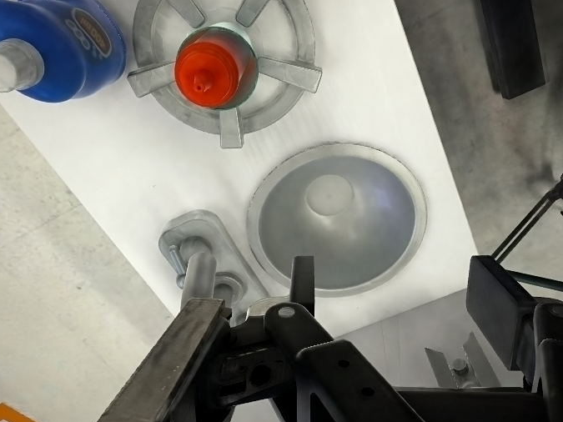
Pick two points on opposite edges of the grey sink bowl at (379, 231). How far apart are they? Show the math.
Physical size ≈ 16.3 cm
Edge pixels: (251, 249), (422, 191)
Apparent size = sqrt((422 - 251)^2 + (249 - 191)^2) = 181 px
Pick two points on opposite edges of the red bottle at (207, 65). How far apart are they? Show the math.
Physical size ≈ 3.4 cm
Edge pixels: (180, 54), (240, 79)
Apparent size = sqrt((240 - 180)^2 + (79 - 54)^2) = 65 px
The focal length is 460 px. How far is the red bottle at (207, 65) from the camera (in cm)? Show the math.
Distance = focal length * physical size / apparent size = 460 * 3.4 / 65 = 24.1 cm
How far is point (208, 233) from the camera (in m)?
0.401
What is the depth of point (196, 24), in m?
0.311
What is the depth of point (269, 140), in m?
0.379
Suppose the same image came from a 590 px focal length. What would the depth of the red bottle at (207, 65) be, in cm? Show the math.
Distance = focal length * physical size / apparent size = 590 * 3.4 / 65 = 30.9 cm
